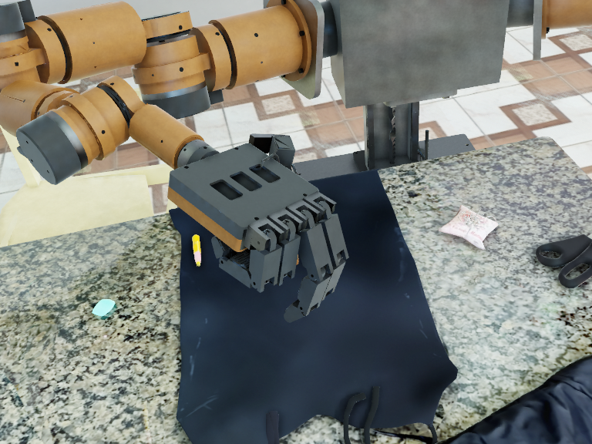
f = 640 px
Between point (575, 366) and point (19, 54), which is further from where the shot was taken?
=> point (19, 54)
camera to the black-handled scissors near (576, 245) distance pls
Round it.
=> 91cm
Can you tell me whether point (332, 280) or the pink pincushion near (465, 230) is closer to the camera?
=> point (332, 280)
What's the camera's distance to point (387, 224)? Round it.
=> 99cm
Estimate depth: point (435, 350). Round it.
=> 79cm
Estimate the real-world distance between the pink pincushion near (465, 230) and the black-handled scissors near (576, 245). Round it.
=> 15cm
